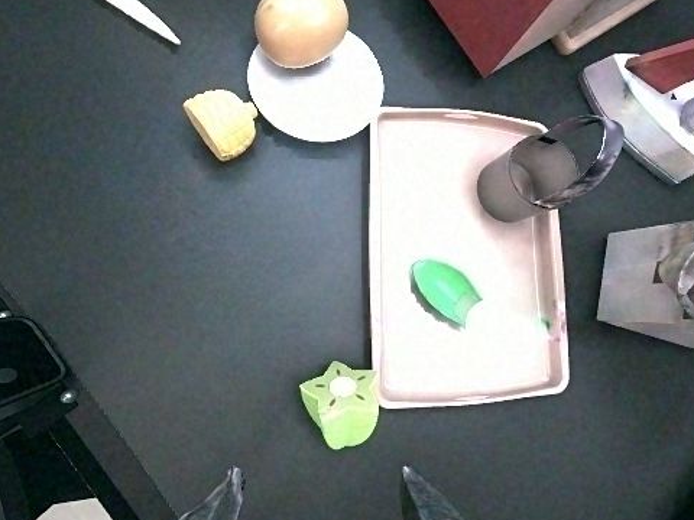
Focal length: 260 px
[INFO] farther target (the brown oval toy seen at column 288, row 18, the grey cylinder seen at column 554, row 163): The grey cylinder.
[INFO] the brown oval toy seen at column 288, row 18 / the grey cylinder seen at column 554, row 163 distance: 207 mm.
[INFO] distance from point column 243, row 85 to the yellow toy food seen at column 230, row 122: 61 mm.
[INFO] distance between the green toy seen at column 346, row 421 and point column 120, row 182: 207 mm.
